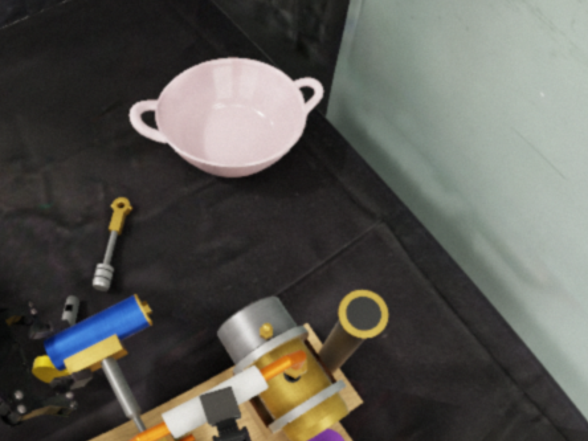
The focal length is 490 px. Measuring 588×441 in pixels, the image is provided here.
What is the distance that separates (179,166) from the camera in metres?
0.56

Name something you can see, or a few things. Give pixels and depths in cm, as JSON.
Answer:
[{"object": "cylinder", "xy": [72, 350], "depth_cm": 33.9}, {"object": "pipe", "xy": [195, 415], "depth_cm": 24.8}, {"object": "piston", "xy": [103, 278], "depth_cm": 46.7}, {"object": "boiler", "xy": [262, 317], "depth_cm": 35.0}, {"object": "pink bowl", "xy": [246, 126], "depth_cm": 56.2}]

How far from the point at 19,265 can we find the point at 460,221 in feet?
2.64

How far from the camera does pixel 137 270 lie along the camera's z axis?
49.4 cm

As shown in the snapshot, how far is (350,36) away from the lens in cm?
93.8

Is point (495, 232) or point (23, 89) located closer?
point (23, 89)

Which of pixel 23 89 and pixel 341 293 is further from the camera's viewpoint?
pixel 23 89

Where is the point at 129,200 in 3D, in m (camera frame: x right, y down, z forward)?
(-0.188, -0.021, 0.534)

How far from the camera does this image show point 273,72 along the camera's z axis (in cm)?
57.1

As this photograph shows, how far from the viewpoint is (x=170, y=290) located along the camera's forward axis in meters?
0.49

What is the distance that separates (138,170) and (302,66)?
1.898 ft

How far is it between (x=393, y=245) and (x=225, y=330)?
9.89 inches

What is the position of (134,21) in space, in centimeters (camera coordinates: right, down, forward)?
(-24.9, -30.6, 68.4)

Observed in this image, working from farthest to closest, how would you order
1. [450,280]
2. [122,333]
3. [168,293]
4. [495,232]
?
1. [495,232]
2. [450,280]
3. [168,293]
4. [122,333]

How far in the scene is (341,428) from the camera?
426mm

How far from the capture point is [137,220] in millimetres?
523

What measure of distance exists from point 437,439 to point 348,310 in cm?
24.7

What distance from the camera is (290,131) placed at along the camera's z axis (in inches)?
21.97
